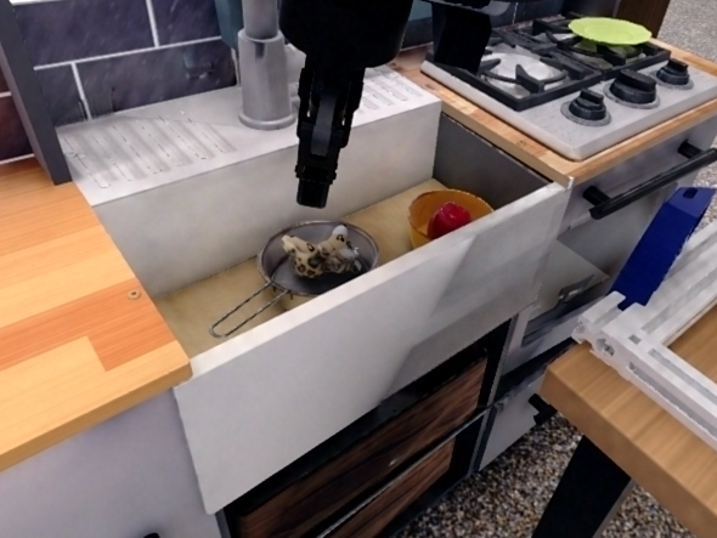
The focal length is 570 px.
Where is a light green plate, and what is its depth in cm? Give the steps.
Position in the image: (611, 38)
Opposite edges: (568, 26), (649, 38)
Span in the image = √((649 − 568)² + (38 − 26)²) = 82 px
Physical span ≈ 9.1 cm
Depth = focal length × physical span / span in the image = 570 × 9.1 / 82 = 63.3 cm
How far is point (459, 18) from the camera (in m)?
0.303
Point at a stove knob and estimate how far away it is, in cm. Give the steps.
Position in the image: (583, 105)
Opposite edges: (572, 99), (606, 111)
Span in the image = √((606 − 572)² + (111 − 99)²) = 36 px
Physical span ≈ 3.3 cm
Depth = focal length × physical span / span in the image = 570 × 3.3 / 36 = 52.2 cm
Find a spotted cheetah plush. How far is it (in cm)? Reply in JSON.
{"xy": [336, 255], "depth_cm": 46.1}
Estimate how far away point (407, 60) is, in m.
0.628
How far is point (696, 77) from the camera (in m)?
0.652
